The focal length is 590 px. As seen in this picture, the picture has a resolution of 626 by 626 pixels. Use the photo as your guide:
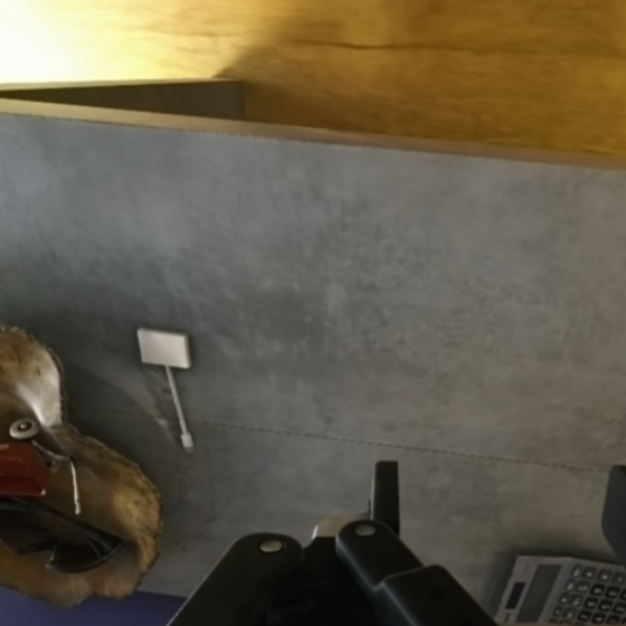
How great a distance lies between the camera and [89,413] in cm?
53.4

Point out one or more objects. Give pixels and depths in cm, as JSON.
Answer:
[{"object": "white rectangular block", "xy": [168, 351], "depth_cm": 48.5}, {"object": "black curved eyewear", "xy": [7, 520], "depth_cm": 55.9}]

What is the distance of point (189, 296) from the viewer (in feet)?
1.54

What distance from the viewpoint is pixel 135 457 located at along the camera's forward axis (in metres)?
0.54

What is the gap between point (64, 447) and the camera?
519mm

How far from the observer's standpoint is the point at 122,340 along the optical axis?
49.9 centimetres

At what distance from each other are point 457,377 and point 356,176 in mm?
157

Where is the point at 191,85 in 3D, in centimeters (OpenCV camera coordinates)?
(-15.6, -30.3, 97.6)

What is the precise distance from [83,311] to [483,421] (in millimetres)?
321

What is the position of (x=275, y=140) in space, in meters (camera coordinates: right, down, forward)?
(-0.018, -0.101, 0.416)

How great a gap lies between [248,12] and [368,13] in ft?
0.65

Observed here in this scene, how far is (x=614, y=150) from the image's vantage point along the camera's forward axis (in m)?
1.03

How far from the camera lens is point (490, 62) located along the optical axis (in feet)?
3.43

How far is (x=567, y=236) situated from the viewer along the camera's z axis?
0.38 meters

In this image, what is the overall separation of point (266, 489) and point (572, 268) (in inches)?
12.41
